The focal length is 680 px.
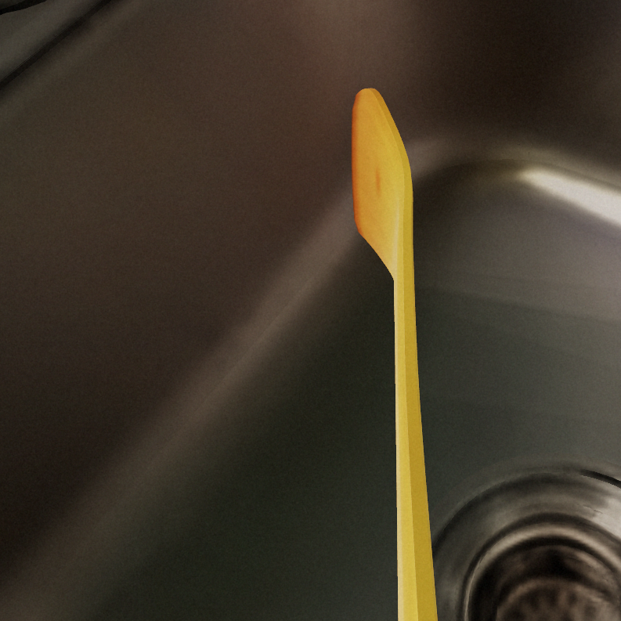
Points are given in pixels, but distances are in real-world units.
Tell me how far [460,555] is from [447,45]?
0.724 feet

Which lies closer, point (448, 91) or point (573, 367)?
point (573, 367)

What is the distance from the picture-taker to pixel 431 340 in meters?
0.310

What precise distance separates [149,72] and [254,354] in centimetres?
13.1

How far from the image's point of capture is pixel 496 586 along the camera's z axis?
0.269m

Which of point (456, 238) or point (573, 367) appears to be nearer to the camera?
point (573, 367)

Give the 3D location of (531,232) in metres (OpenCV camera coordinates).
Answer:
(0.109, -0.038, 0.327)

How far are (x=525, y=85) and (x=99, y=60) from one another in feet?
0.625

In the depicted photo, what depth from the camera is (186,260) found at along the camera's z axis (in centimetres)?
27.8

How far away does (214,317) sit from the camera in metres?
0.301

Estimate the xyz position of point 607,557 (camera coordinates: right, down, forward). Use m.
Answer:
(0.120, 0.100, 0.259)

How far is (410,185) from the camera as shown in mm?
231

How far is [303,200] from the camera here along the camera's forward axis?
0.316 metres

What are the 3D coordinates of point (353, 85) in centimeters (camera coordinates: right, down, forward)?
(2.0, -10.0, 30.8)

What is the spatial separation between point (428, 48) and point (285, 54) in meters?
0.072

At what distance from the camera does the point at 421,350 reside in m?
0.308

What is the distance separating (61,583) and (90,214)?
15.0 cm

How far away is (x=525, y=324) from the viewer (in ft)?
0.989

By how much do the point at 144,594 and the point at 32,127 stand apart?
18.1cm

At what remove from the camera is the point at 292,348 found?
322 mm
